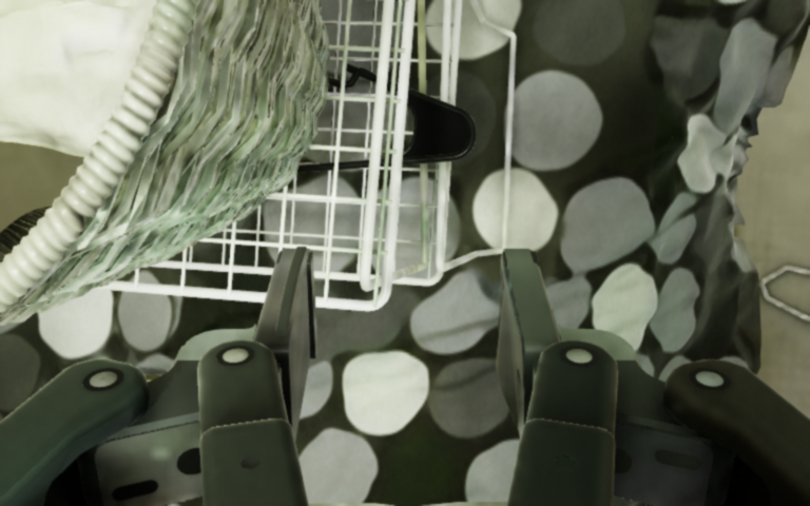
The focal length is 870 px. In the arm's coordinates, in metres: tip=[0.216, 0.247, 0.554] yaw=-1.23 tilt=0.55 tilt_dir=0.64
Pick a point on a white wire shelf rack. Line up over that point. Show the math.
White wire shelf rack: at (445, 180)
Going straight down, the gripper lands at: (525, 294)
Gap right in the image ≈ -0.050 m
Gap up in the image ≈ 0.080 m
Image right, in the arm's axes = (cos(yaw), sin(yaw)) = (cos(-1.23), sin(-1.23)) = (0.334, -0.942)
Image up, in the arm's axes = (-sin(yaw), cos(yaw)) = (0.942, 0.334)
Move = gap right × image right + gap up × image up = -0.050 × (0.334, -0.942) + 0.080 × (0.942, 0.334) = (0.059, 0.074) m
Goal = tip + move = (0.216, 0.247) + (0.059, 0.074) = (0.275, 0.321) m
Distance to move = √(0.059² + 0.074²) = 0.095 m
Lined up before the move (within 0.02 m)? 0.095 ≥ 0.02, so no
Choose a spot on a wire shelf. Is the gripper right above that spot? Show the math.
Wire shelf: at (377, 131)
Going straight down, the gripper lands at: (525, 294)
Gap right in the image ≈ -0.061 m
Gap up in the image ≈ 0.082 m
Image right, in the arm's axes = (cos(yaw), sin(yaw)) = (cos(-1.23), sin(-1.23)) = (0.334, -0.942)
Image up, in the arm's axes = (-sin(yaw), cos(yaw)) = (0.942, 0.334)
Move = gap right × image right + gap up × image up = -0.061 × (0.334, -0.942) + 0.082 × (0.942, 0.334) = (0.057, 0.085) m
Goal = tip + move = (0.216, 0.247) + (0.057, 0.085) = (0.273, 0.332) m
Distance to move = √(0.057² + 0.085²) = 0.102 m
Lined up (within 0.02 m)? 0.102 ≥ 0.02, so no
